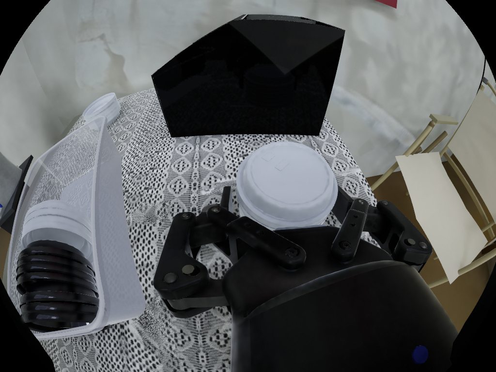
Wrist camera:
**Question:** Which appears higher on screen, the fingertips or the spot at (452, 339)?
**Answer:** the fingertips

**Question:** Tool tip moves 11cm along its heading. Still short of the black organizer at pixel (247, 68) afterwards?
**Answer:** nope

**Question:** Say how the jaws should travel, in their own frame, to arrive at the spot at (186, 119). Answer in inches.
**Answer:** 4.2 to the left, then 2.4 up, then 3.2 forward

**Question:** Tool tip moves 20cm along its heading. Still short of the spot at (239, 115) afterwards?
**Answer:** nope

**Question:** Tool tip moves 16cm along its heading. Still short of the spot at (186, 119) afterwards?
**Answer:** nope

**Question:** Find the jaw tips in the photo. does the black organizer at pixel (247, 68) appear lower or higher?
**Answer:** higher

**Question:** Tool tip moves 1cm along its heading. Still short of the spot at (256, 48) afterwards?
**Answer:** yep

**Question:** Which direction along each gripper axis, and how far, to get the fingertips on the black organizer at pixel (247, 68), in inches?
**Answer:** 1.1 to the left, then 4.5 up, then 1.8 forward

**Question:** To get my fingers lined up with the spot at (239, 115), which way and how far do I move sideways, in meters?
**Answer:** 0.038 to the left

